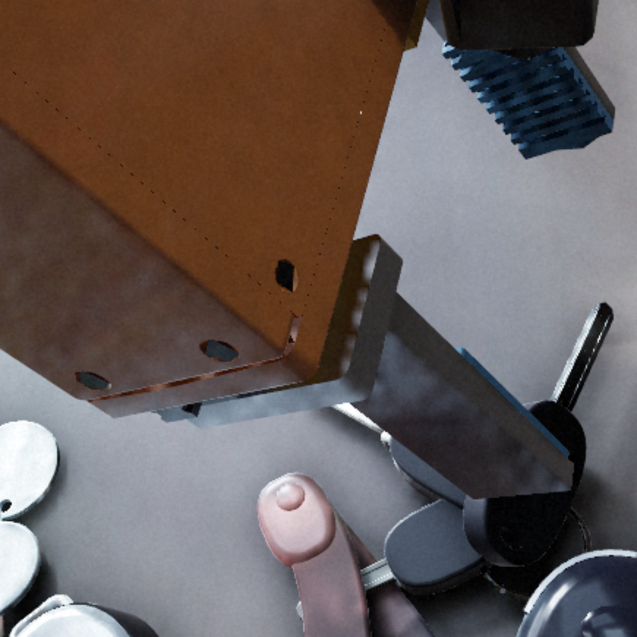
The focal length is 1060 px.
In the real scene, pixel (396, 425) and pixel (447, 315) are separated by 0.108 m, point to point.
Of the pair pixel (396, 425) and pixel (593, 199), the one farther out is pixel (593, 199).
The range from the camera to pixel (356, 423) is 0.291 m.
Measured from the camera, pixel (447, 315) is 0.304 m away.
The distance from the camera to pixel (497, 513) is 0.243 m.
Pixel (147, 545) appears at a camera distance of 0.286 m.
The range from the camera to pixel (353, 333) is 0.154 m.
